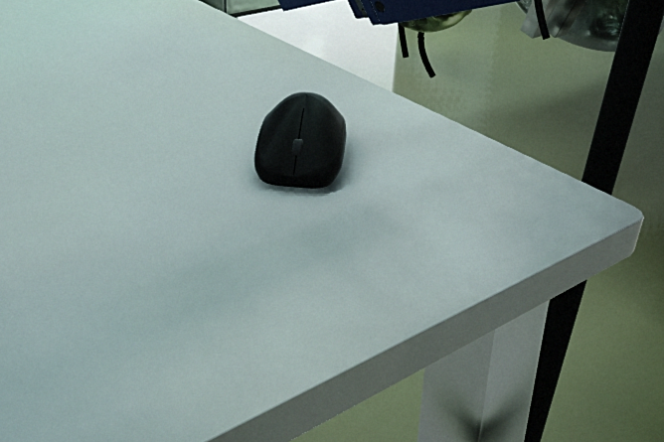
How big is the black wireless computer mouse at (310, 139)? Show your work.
True size ≈ 5.5 cm
Edge pixels: (258, 134), (345, 144)
Size in pixels = √((345 − 258)² + (144 − 134)²) = 88 px
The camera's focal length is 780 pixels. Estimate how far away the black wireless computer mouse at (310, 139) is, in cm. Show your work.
Distance = focal length × true size ÷ size in pixels = 780 × 5.5 ÷ 88 = 48.8 cm
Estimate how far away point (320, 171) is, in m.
0.469
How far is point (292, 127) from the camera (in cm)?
48.9
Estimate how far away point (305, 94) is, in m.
0.514
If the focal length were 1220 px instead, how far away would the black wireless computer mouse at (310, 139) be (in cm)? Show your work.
Distance = focal length × true size ÷ size in pixels = 1220 × 5.5 ÷ 88 = 76.2 cm
